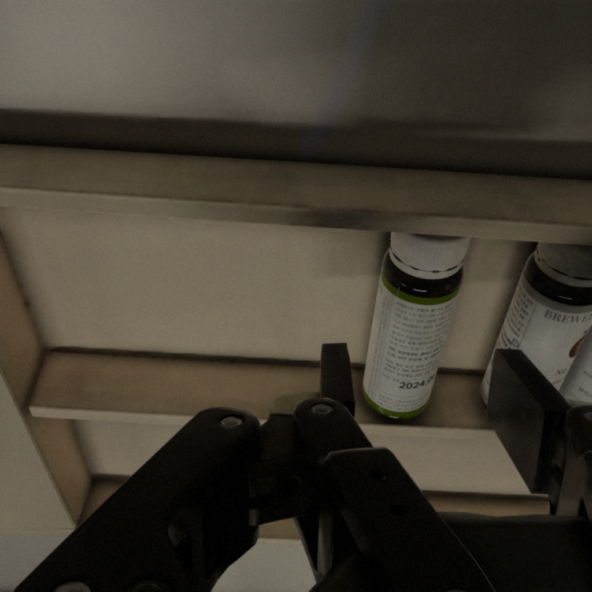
The white bottle at (x=401, y=347) and pixel (x=21, y=256) sit about 4.9 inches from each other.
Pixel (x=471, y=272) and pixel (x=461, y=40) sit about 2.9 inches from each other.
Pixel (x=495, y=574) and pixel (x=572, y=432) sit about 1.8 inches from each other.
Pixel (x=145, y=214) and pixel (x=510, y=547) sit about 4.4 inches from each other.
Of the white bottle at (x=401, y=347) and pixel (x=510, y=547), the shallower in depth is pixel (x=510, y=547).
From where the picture was taken, pixel (x=461, y=40) is about 5.8 inches away.
Along the camera's viewing axis, pixel (x=495, y=574) is 3.3 inches out.
